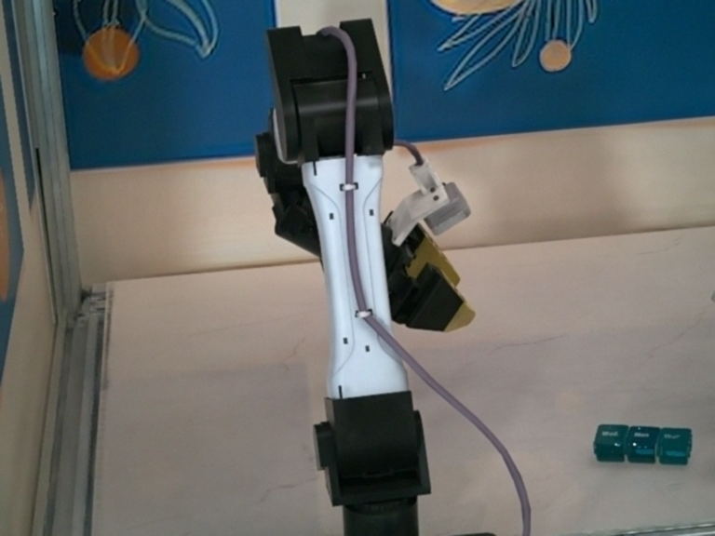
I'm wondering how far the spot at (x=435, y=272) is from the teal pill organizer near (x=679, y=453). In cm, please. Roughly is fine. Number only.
28

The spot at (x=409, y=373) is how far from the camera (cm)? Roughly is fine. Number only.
224

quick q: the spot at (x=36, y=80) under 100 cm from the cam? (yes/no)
no

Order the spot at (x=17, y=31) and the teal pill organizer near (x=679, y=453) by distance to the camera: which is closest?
teal pill organizer near (x=679, y=453)

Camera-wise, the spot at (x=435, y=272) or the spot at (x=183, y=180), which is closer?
spot at (x=435, y=272)

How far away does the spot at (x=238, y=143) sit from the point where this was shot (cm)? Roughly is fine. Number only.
251

